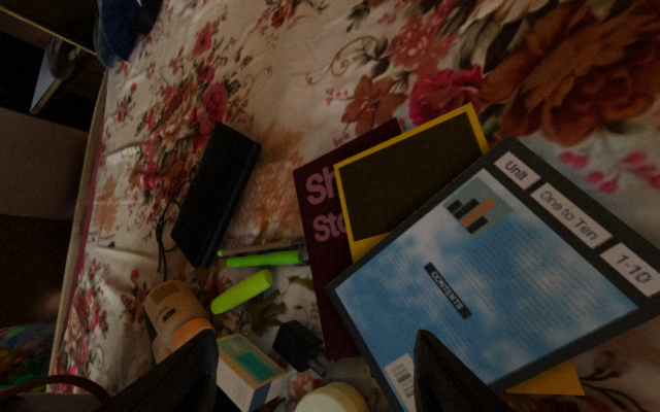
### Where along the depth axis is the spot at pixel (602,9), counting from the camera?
It's 185 millimeters away.

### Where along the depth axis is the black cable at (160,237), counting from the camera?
It's 481 millimeters away.

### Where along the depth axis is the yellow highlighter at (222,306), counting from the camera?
It's 338 millimeters away.

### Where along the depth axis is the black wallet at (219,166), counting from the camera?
It's 367 millimeters away.

